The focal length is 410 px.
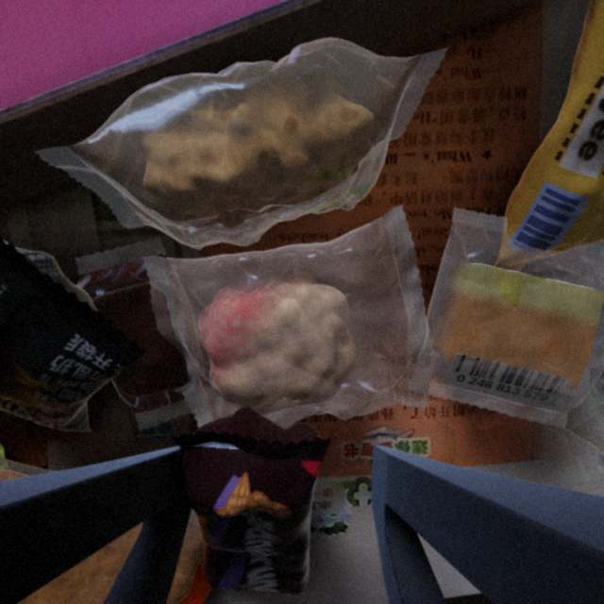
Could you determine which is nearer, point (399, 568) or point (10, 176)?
point (399, 568)

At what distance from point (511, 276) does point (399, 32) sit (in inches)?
2.54

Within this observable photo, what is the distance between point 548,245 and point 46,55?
13.4cm

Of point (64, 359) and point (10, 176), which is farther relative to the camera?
point (10, 176)

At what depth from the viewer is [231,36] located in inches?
2.89

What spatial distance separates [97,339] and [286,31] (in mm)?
68

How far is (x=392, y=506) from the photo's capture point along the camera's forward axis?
0.076 m

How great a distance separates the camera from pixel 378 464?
0.288ft

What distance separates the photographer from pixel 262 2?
10.3 cm

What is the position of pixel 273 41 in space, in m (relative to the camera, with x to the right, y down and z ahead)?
(-0.006, -0.051, 0.080)

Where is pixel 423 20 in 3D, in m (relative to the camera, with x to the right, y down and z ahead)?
(0.028, -0.065, 0.096)

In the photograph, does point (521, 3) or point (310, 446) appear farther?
point (521, 3)

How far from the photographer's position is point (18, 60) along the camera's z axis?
10.4 cm

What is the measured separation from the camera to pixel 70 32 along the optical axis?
10.3 cm

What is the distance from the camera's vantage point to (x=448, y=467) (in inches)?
2.46

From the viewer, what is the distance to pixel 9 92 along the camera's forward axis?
105mm

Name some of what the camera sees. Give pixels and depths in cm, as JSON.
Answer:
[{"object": "dark purple snack bar", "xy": [253, 477], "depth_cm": 8.0}, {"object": "clear packet", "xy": [297, 142], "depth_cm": 7.6}]
